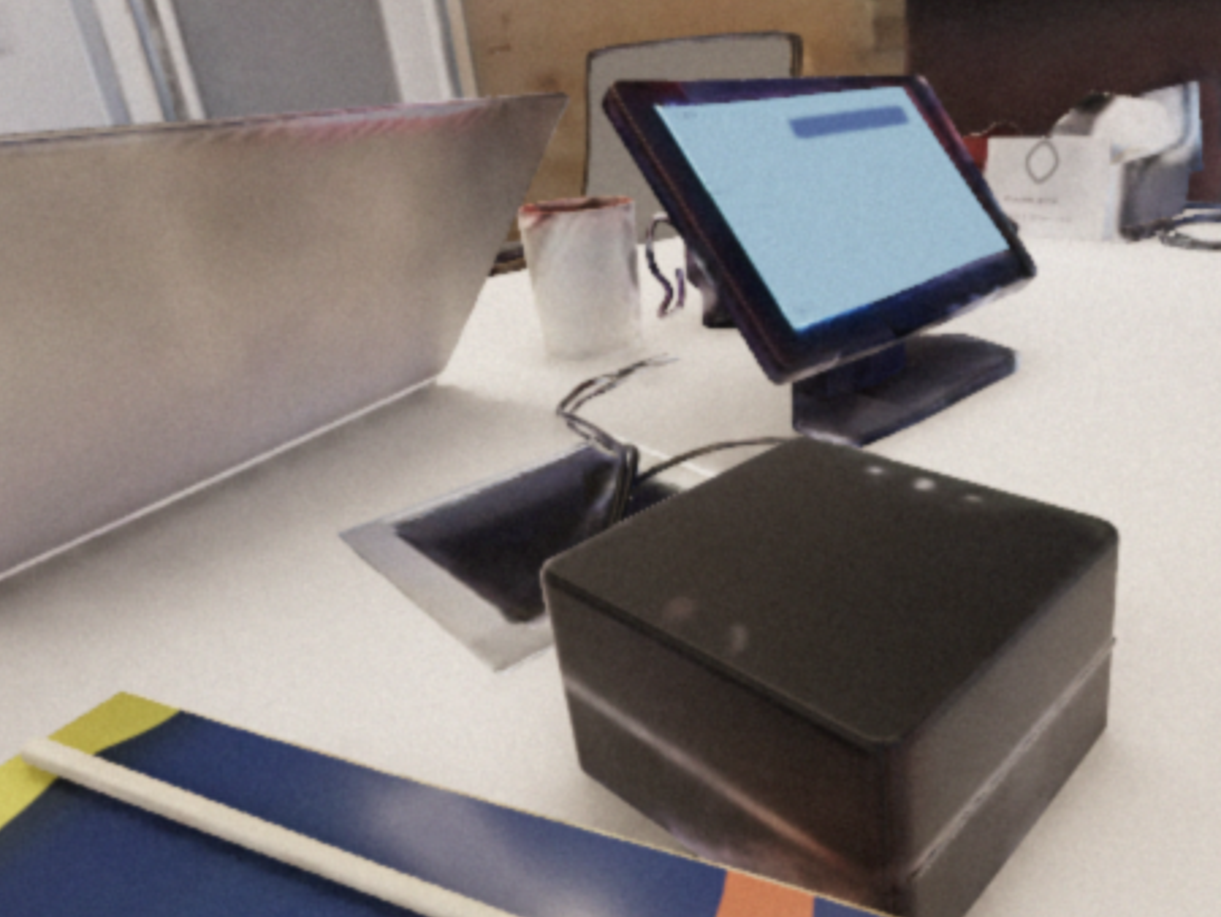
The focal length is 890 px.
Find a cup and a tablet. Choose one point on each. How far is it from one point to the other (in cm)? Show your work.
Cup: at (603, 248), depth ≈ 63.2 cm
Tablet: at (885, 240), depth ≈ 51.1 cm
Offset in the image plane ≈ 18.3 cm
Depth offset = 63.2 − 51.1 = 12.1 cm
Distance = √(offset in the image plane² + depth offset²) = √(18.3² + 12.1²) = 21.9 cm
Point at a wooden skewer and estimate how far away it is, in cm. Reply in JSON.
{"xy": [52, 752], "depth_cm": 20.9}
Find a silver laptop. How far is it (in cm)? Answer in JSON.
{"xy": [153, 359], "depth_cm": 37.4}
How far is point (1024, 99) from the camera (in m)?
1.223
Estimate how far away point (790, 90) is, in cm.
52.8
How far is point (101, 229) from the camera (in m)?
0.308
